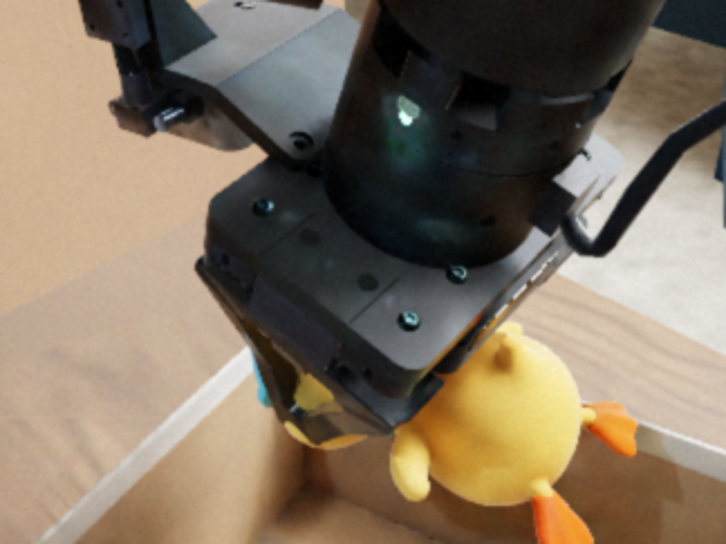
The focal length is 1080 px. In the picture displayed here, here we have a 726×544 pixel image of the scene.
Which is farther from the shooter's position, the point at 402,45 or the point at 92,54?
the point at 92,54

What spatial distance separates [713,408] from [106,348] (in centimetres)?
30.9

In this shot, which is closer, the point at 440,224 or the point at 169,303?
the point at 440,224

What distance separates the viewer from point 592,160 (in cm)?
29.0

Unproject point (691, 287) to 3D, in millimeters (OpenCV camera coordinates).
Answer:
(566, 28, 1912)

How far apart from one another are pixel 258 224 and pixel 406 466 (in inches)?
3.45

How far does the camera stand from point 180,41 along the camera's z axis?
0.921ft

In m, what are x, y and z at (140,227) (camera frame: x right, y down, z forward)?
(-0.135, -0.027, 0.646)

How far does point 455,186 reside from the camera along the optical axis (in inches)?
9.16

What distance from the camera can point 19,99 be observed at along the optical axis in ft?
1.791

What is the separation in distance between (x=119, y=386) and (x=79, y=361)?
3.2cm

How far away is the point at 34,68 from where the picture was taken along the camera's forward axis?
21.48 inches

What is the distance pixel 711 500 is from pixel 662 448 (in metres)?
0.024

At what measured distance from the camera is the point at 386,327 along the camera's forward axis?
0.788ft

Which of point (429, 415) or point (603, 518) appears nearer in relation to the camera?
point (429, 415)

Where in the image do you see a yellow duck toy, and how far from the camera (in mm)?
(532,408), 295 mm

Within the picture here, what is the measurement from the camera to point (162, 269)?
0.630 meters

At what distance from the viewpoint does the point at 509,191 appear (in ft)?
0.772
